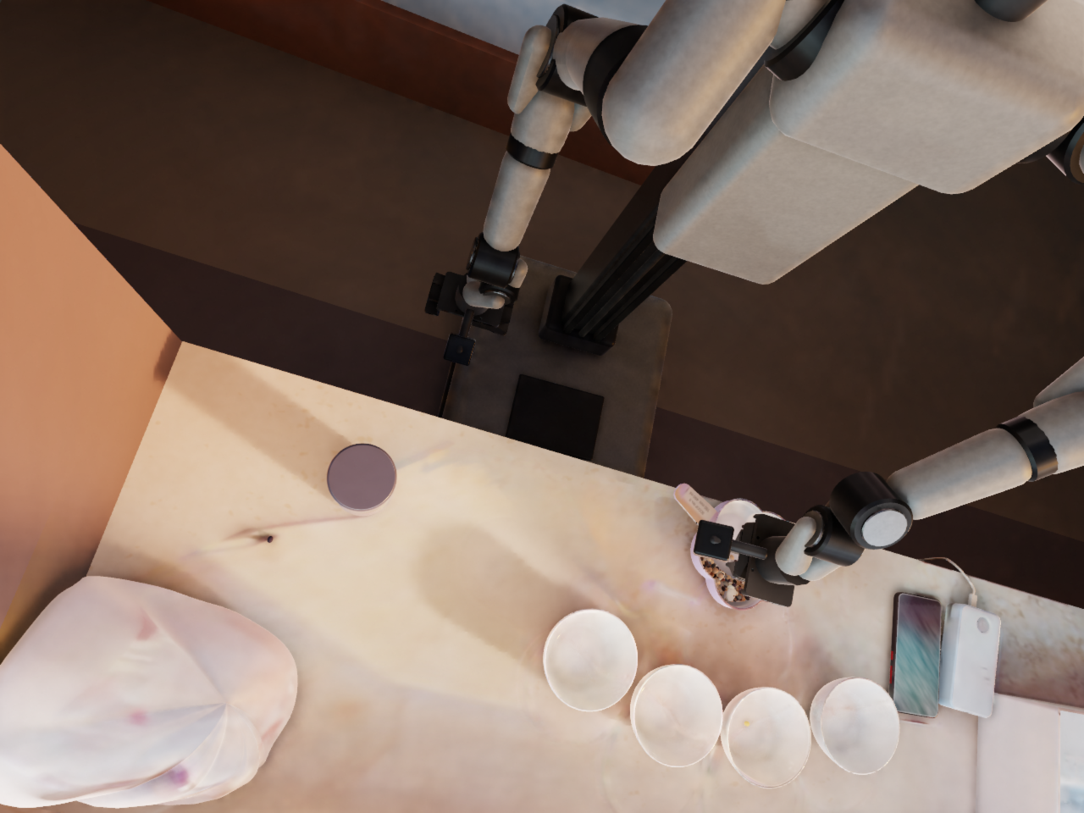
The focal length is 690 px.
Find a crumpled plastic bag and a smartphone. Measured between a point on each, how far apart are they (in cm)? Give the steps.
Crumpled plastic bag: pixel (206, 687), depth ≈ 69.3 cm
Smartphone: pixel (915, 611), depth ≈ 100.3 cm
Gap across the image ≈ 88.0 cm
Depth gap = 100.3 - 69.3 = 31.0 cm
Distance = √(gap across the image² + depth gap²) = √(88.0² + 31.0²) = 93.3 cm
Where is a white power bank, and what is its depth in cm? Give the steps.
Pixel: (959, 677)
Opposite edges: (963, 711), (973, 606)
Span in pixels = √((973 - 963)² + (711 - 606)²) = 105 px
True span ≈ 14.6 cm
Depth = focal length · true span / span in pixels = 690 · 14.6 / 105 = 95.9 cm
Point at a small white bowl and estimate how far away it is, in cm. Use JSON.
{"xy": [679, 696], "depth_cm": 90.4}
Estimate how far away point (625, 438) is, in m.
1.545
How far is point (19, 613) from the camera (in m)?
0.648
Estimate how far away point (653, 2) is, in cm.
146.3
